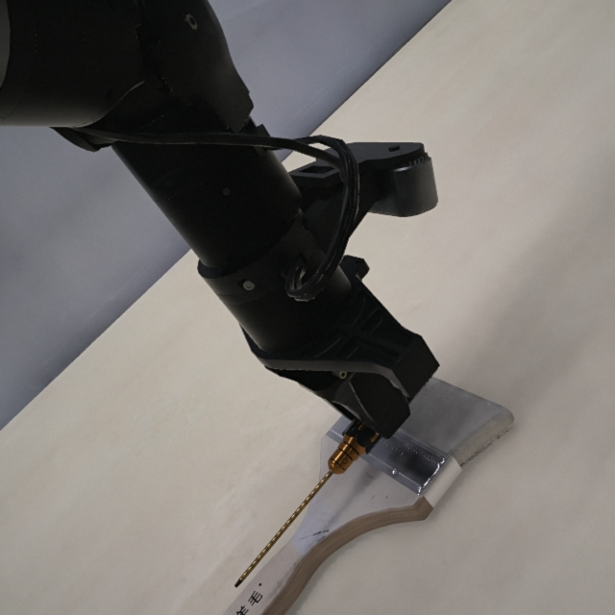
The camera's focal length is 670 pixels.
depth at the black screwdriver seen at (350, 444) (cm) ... 37
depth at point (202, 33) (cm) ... 26
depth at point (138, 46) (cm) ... 24
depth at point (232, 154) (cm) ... 28
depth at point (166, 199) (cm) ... 28
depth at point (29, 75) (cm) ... 20
